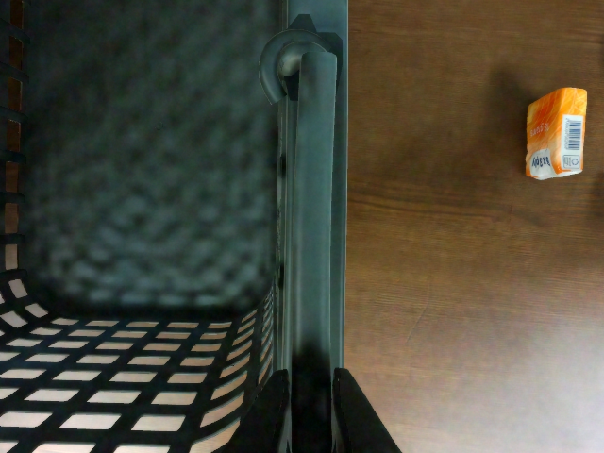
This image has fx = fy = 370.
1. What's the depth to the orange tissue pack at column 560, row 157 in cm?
Roughly 32.0 centimetres from the viewpoint.
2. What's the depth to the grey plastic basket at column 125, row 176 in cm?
Roughly 34.8 centimetres from the viewpoint.
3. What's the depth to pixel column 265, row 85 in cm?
Roughly 10.2 centimetres from the viewpoint.
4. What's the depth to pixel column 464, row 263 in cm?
Roughly 37.2 centimetres from the viewpoint.
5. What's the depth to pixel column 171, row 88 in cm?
Roughly 34.8 centimetres from the viewpoint.
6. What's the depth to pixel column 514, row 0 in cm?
Roughly 37.1 centimetres from the viewpoint.
